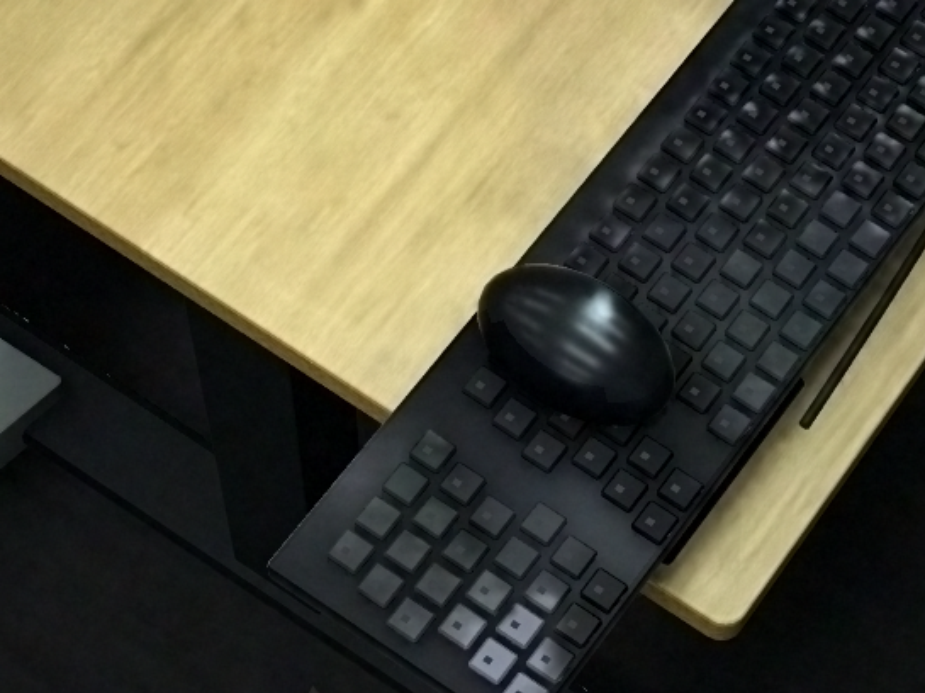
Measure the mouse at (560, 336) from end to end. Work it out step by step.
Physical size ≈ 9.2 cm
Opposite edges: (480, 296), (672, 392)
Size in the image = √((672 - 480)² + (392 - 296)²) = 215 px
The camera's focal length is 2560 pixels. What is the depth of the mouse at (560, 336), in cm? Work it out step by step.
Distance = focal length · physical size / size in the image = 2560 · 9.2 / 215 = 109.5 cm
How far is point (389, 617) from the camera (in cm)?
105.4
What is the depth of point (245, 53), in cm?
124.4
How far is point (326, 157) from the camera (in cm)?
122.4
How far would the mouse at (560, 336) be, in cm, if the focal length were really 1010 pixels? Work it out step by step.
Distance = focal length · physical size / size in the image = 1010 · 9.2 / 215 = 43.2 cm
